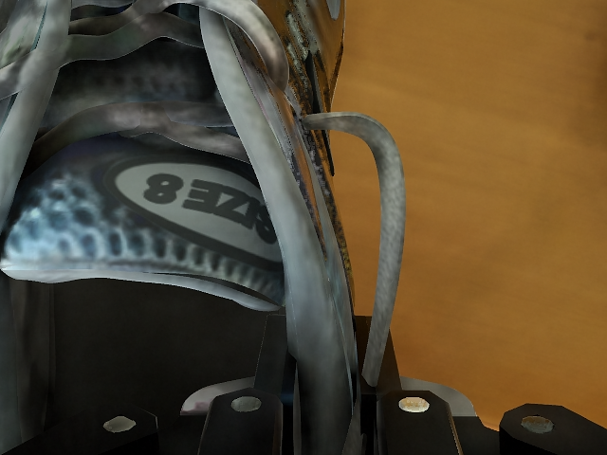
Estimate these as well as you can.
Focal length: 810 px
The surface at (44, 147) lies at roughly 5.1 inches from the camera.
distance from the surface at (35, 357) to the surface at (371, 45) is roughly 6.2 inches
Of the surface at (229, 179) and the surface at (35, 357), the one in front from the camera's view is the surface at (229, 179).
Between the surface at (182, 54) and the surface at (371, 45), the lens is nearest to the surface at (182, 54).
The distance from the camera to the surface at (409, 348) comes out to 10.3 inches.
